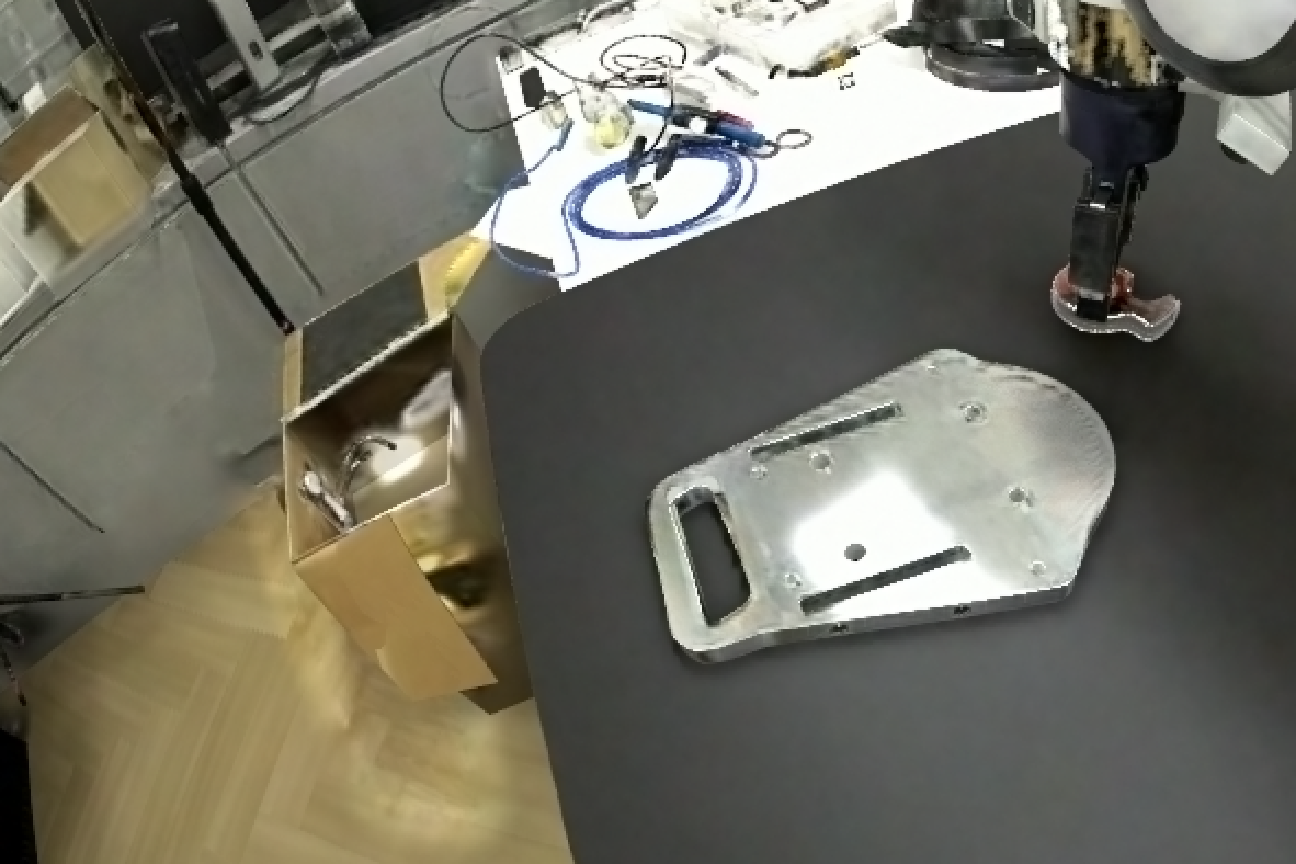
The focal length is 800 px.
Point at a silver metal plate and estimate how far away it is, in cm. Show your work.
Pixel: (979, 474)
Edges: (651, 537), (1113, 455)
Apparent span = √((1113 - 651)² + (537 - 455)²) = 469 px
Actual span ≈ 28.4 cm
Depth = focal length × actual span / apparent span = 800 × 28.4 / 469 = 48.4 cm
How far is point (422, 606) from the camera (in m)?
0.869
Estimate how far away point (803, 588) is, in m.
0.442
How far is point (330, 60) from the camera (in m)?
1.371
